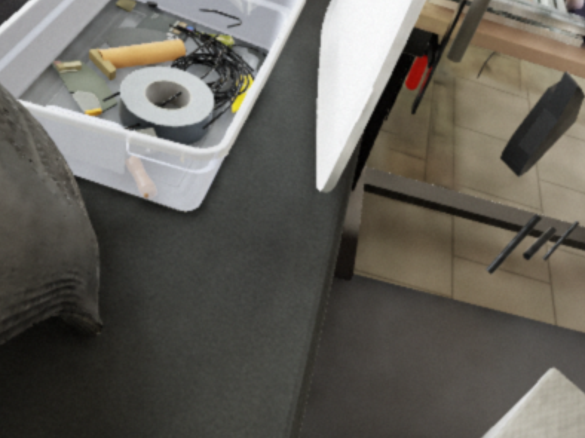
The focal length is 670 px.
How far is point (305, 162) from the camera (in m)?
1.203
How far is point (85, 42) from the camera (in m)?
1.246
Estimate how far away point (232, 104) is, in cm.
119.7
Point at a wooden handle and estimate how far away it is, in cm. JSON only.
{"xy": [115, 58], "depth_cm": 120.2}
